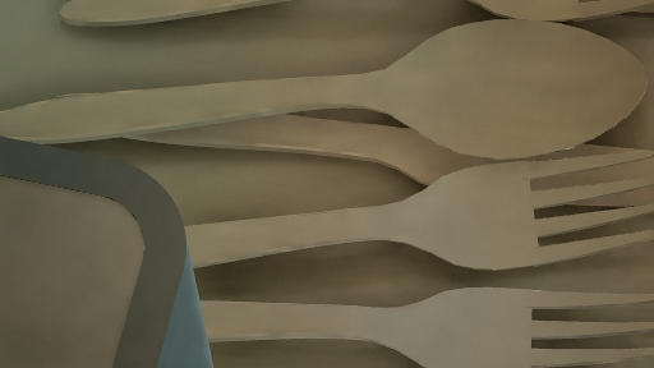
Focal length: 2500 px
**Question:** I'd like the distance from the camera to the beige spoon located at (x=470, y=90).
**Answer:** 57.4 centimeters

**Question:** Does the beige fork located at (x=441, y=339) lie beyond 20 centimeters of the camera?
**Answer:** yes

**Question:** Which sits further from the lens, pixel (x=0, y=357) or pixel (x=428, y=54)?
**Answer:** pixel (x=428, y=54)

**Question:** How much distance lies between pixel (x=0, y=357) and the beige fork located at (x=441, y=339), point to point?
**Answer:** 30.8 centimeters

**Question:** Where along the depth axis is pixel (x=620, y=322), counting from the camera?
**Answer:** 54.7 centimeters

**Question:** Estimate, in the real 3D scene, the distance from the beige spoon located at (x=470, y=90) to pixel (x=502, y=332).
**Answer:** 5.9 centimeters

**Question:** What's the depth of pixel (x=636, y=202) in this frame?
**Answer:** 56.3 centimeters

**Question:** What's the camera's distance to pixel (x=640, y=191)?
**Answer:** 56.4 centimeters

